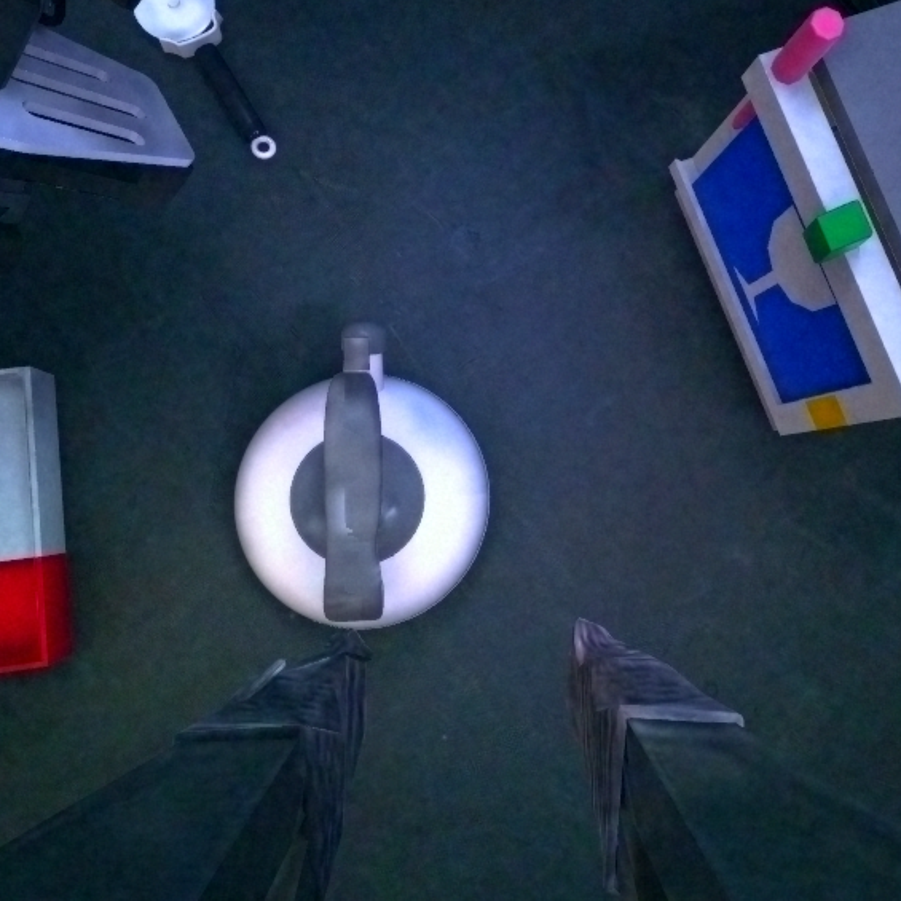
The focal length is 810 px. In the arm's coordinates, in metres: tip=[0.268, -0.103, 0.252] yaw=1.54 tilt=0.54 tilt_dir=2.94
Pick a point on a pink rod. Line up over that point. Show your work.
Pink rod: pixel (786, 64)
Where the gripper would land: (418, 544)
Error right in the image ≈ 0.132 m
Error up in the image ≈ 0.179 m
Image right, in the arm's axes = (cos(yaw), sin(yaw)) = (cos(1.54), sin(1.54)) = (0.031, 1.000)
Image up, in the arm's axes = (-sin(yaw), cos(yaw)) = (-1.000, 0.031)
Move = error right × image right + error up × image up = 0.132 × (0.031, 1.000) + 0.179 × (-1.000, 0.031) = (-0.175, 0.138) m
Target = tip + move = (0.268, -0.103) + (-0.175, 0.138) = (0.093, 0.035) m
Length of the move = √((-0.175)² + 0.138²) = 0.223 m
Already lined up (within 0.02 m)? 0.223 ≥ 0.02, so no
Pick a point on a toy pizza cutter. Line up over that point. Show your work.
Toy pizza cutter: pixel (173, 7)
Where the gripper would land: (418, 544)
Error right in the image ≈ -0.131 m
Error up in the image ≈ 0.278 m
Image right, in the arm's axes = (cos(yaw), sin(yaw)) = (cos(1.54), sin(1.54)) = (0.031, 1.000)
Image up, in the arm's axes = (-sin(yaw), cos(yaw)) = (-1.000, 0.031)
Move = error right × image right + error up × image up = -0.131 × (0.031, 1.000) + 0.278 × (-1.000, 0.031) = (-0.282, -0.122) m
Target = tip + move = (0.268, -0.103) + (-0.282, -0.122) = (-0.014, -0.225) m
Length of the move = √((-0.282)² + (-0.122)²) = 0.307 m
Already lined up (within 0.02 m)? 0.307 ≥ 0.02, so no
